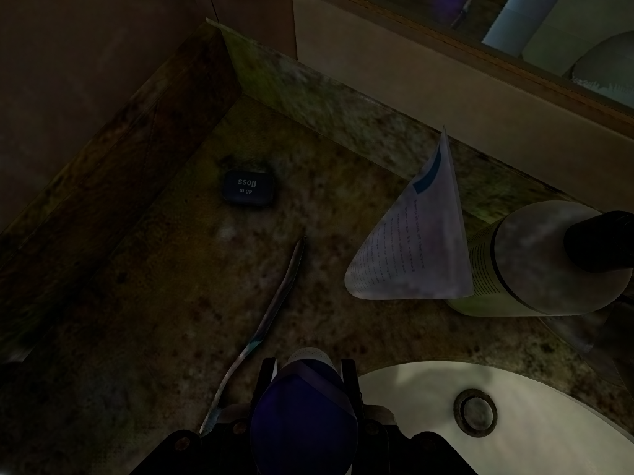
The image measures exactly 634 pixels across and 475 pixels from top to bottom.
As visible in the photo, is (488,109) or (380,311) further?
(380,311)

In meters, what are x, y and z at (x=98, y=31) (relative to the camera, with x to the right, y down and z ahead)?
(-0.146, -0.138, 0.193)

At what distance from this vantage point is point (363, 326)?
0.854ft

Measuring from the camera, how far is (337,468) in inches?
3.35

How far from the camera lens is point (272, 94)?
301 millimetres

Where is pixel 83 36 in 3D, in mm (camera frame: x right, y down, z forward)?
(-152, -131, 187)

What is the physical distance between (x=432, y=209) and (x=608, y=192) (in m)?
0.163

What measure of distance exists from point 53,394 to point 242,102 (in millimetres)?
330

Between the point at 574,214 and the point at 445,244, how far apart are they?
10.5cm

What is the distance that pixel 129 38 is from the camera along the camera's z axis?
0.212 m

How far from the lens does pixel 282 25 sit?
0.707 ft

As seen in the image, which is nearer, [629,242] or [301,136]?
[629,242]

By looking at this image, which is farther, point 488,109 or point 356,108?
point 356,108

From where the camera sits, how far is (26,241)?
0.670 ft

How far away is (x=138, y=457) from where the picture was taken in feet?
0.768

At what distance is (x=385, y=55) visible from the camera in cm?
19.1

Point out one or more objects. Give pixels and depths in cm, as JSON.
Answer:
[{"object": "toothbrush", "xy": [296, 256], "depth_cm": 26.6}, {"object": "sink drain stopper", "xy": [475, 408], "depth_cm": 37.2}]

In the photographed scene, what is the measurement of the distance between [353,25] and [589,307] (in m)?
0.211
